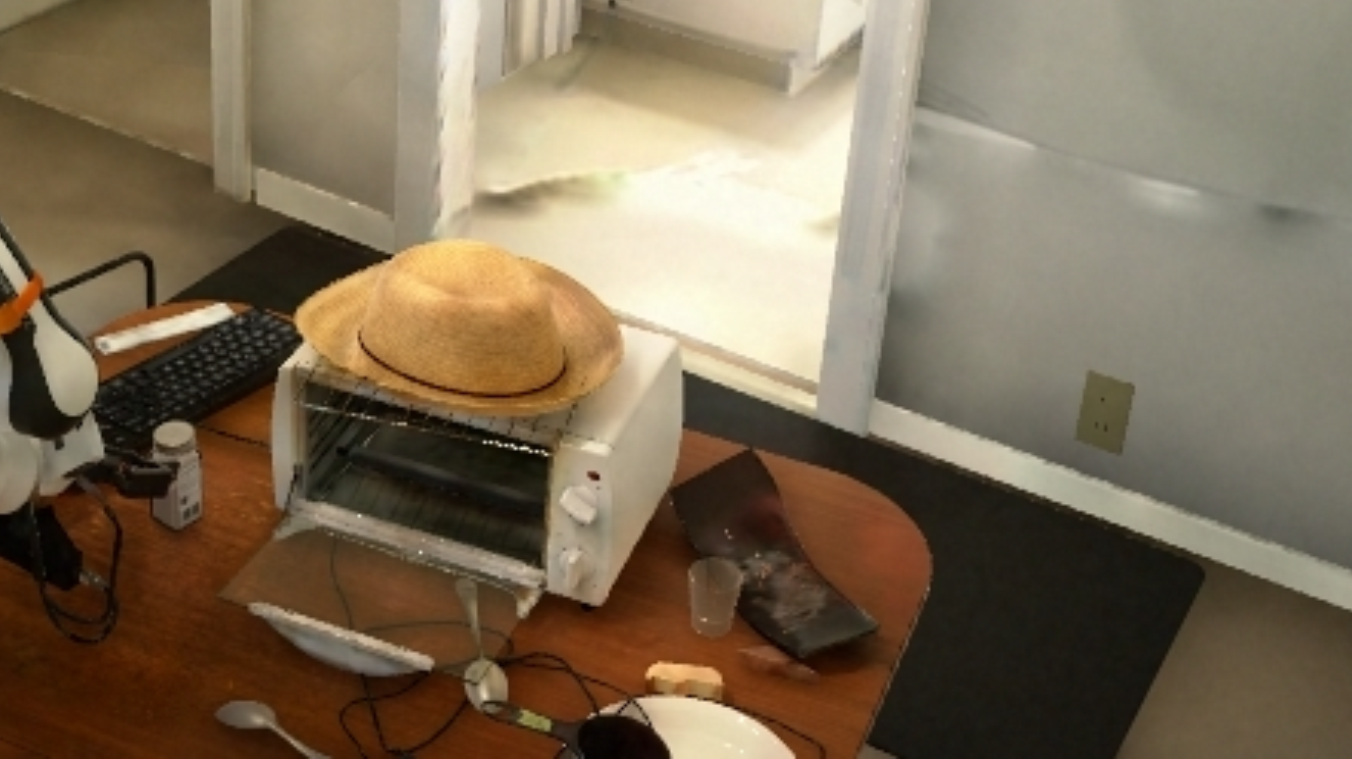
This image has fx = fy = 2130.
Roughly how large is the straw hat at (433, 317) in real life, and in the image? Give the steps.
True size ≈ 31.2 cm
Opposite edges: (333, 284), (609, 376)
Size in pixels = sqrt((609 - 333)^2 + (376 - 284)^2) = 291 px
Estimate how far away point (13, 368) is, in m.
1.85
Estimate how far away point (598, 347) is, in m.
2.15
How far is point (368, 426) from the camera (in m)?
2.34
